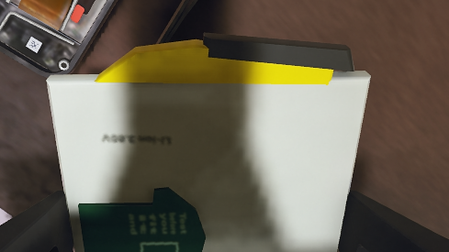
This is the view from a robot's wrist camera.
Q1. Looking down the gripper's axis, how far ahead of the tips is the metal tweezers (centimetres)?
A1. 4.9

Q2. how far is the metal tweezers off the gripper centerline, left or right (centimetres)?
A2. left 0.9

